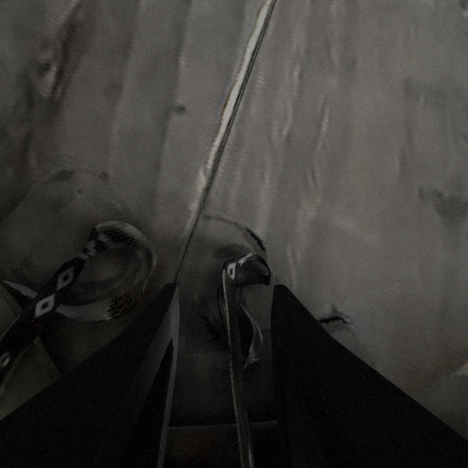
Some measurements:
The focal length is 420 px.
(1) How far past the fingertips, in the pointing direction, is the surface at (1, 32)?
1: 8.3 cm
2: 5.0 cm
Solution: 1: 8.3 cm
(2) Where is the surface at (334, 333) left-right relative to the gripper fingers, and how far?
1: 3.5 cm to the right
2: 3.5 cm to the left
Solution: 1: 3.5 cm to the right
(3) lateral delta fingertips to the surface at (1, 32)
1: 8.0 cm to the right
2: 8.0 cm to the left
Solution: 2: 8.0 cm to the left
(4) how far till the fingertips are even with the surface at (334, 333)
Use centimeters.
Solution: 0.8 cm.
